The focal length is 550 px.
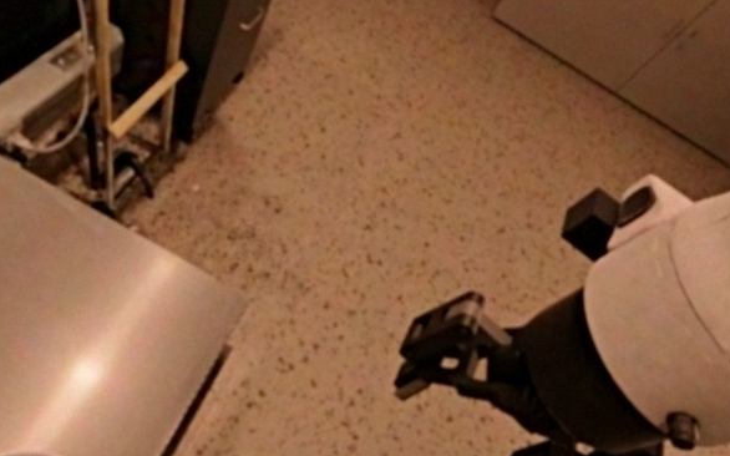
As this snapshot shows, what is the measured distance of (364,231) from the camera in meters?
1.96

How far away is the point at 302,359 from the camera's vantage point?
5.295ft

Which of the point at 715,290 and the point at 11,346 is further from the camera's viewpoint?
the point at 11,346

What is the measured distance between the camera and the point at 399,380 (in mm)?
358

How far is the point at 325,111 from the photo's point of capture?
2.19 m

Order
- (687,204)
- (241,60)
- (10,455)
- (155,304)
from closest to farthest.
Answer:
1. (687,204)
2. (10,455)
3. (155,304)
4. (241,60)

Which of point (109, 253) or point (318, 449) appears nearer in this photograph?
point (109, 253)

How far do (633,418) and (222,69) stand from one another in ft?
5.48

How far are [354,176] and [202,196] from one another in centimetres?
59.0

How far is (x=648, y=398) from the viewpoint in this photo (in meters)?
0.22

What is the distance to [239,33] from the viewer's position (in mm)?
1645

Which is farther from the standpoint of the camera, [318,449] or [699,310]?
[318,449]

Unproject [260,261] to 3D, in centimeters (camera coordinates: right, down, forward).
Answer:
(-32.5, 9.7, 171.7)

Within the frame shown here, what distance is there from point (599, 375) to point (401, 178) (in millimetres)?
1953

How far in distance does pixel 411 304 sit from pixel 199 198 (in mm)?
781

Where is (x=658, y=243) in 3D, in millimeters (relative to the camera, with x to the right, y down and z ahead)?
(118, 5, 223)

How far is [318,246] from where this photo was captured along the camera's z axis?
183.9 cm

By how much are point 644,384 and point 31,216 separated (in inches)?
25.59

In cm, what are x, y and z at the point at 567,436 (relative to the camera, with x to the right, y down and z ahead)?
(10.5, 10.8, 29.9)

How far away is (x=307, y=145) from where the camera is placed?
2052 millimetres

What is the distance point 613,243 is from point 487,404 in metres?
1.66

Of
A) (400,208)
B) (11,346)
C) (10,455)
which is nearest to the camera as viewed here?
(10,455)

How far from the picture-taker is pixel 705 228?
0.21 m
